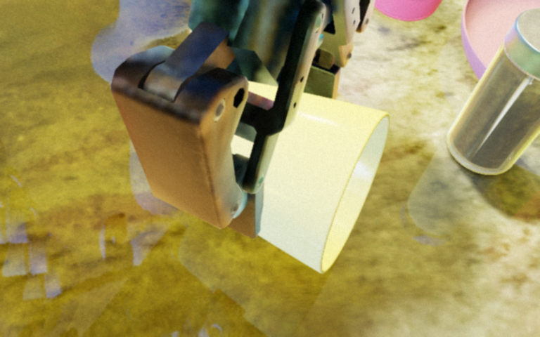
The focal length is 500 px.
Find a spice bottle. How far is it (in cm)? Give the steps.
Position in the image: (515, 124)
Edges: (470, 96), (536, 136)
Apparent size = √((536 − 470)² + (136 − 96)²) = 77 px
True size ≈ 4.2 cm
Distance = focal length × true size / apparent size = 500 × 4.2 / 77 = 27.3 cm
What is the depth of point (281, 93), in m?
0.16
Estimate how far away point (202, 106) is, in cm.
11.5
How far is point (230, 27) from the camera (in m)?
0.13
